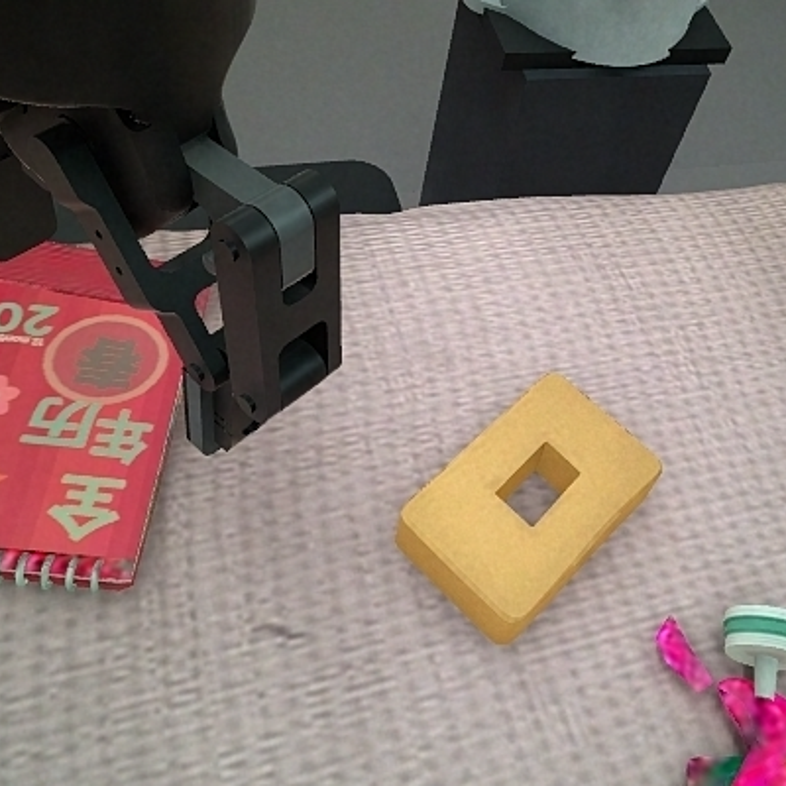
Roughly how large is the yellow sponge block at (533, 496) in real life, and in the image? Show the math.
True size ≈ 11.6 cm
Edge pixels: (440, 591), (612, 418)
Size in pixels = √((612 - 440)² + (591 - 418)²) = 244 px
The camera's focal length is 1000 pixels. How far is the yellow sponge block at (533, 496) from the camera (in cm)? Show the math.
Distance = focal length · true size / size in pixels = 1000 · 11.6 / 244 = 47.5 cm
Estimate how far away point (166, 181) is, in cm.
20.5
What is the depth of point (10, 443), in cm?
42.8
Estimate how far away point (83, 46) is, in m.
0.175
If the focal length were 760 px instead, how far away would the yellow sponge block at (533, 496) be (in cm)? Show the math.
Distance = focal length · true size / size in pixels = 760 · 11.6 / 244 = 36.1 cm
